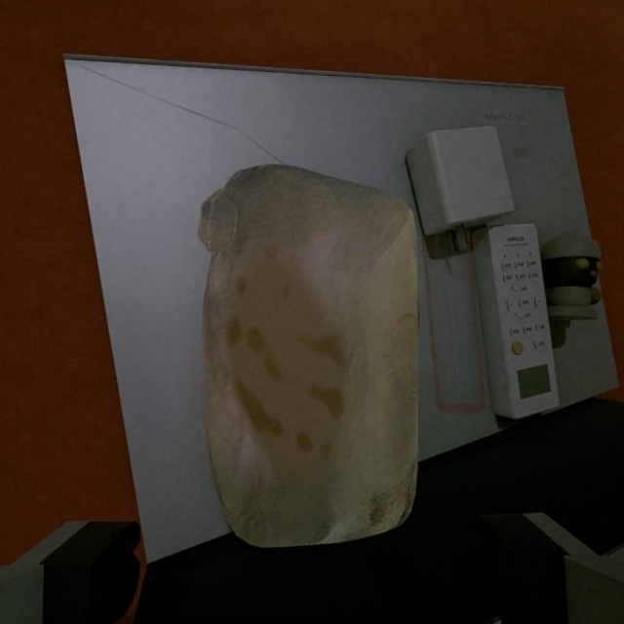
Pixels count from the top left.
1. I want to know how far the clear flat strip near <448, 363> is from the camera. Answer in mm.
about 203 millimeters
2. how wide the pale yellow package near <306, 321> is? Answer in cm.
about 8.5 centimeters
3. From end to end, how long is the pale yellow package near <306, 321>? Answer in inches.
about 5.6 inches
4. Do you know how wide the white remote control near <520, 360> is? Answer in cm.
about 4.5 centimeters
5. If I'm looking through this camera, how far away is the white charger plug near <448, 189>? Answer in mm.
about 202 millimeters
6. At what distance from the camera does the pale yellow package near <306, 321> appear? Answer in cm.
about 11.9 centimeters
